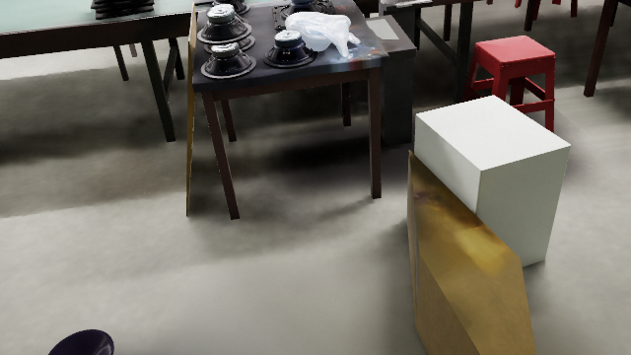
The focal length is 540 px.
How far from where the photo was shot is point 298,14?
2133 millimetres

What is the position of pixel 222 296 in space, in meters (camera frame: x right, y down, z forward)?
(-0.343, 0.438, 1.985)

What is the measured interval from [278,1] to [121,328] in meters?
1.611

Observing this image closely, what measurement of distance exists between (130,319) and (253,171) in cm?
98.9

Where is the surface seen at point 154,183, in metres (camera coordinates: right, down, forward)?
(-0.790, 0.031, 2.640)

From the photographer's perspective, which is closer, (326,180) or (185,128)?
(326,180)

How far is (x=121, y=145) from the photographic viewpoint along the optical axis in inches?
117.44

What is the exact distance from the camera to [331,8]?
7.848 ft

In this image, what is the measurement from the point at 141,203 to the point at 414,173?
1.300 meters

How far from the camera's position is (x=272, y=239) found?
223.3 cm

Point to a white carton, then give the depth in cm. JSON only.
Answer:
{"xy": [497, 184], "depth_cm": 171.7}

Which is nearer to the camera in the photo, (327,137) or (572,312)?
(572,312)

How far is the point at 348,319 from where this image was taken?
1855 mm

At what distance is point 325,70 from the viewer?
1.982 m

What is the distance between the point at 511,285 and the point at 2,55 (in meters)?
2.437

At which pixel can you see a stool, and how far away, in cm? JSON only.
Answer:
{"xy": [522, 50], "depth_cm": 258.6}

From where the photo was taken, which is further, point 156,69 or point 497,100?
point 156,69

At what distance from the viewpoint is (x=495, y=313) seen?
1405 mm

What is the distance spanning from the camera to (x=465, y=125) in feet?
6.210

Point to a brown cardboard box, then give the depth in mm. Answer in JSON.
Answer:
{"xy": [476, 299], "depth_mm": 1448}
